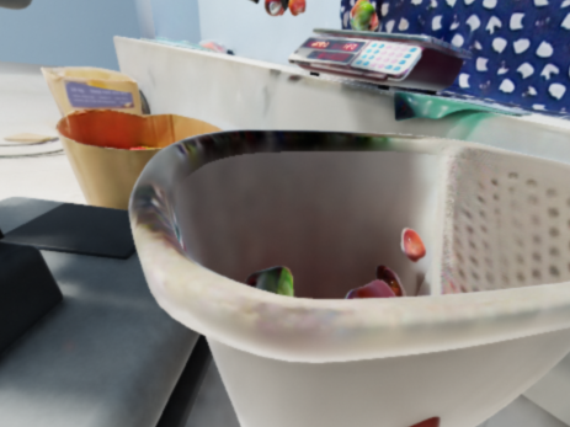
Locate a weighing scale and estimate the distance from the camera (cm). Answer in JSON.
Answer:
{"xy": [433, 44], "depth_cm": 59.7}

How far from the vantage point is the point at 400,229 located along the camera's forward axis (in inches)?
17.35

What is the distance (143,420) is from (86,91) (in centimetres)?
146.5

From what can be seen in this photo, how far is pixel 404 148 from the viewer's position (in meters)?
0.41

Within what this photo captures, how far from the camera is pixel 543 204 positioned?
0.31 m

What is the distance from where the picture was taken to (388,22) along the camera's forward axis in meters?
0.98

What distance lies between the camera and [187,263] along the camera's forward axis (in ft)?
0.36

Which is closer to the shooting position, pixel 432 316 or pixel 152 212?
pixel 432 316

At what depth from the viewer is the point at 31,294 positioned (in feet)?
1.16

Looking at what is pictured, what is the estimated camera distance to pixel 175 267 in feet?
0.35

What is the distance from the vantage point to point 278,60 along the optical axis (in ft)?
4.77

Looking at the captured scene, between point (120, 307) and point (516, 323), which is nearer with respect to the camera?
point (516, 323)

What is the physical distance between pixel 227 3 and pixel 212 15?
15.8cm

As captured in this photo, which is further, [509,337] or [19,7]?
[19,7]

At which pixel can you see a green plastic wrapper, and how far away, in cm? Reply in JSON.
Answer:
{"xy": [404, 100], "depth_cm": 53.0}

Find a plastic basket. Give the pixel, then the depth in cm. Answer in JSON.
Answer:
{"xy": [352, 364], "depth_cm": 12.0}

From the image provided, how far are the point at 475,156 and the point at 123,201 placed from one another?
27.39 inches

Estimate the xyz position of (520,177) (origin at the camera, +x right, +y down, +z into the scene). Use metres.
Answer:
(0.316, -0.043, 0.340)

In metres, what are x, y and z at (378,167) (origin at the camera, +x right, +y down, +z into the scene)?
(0.145, -0.058, 0.412)

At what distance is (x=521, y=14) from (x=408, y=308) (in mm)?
965
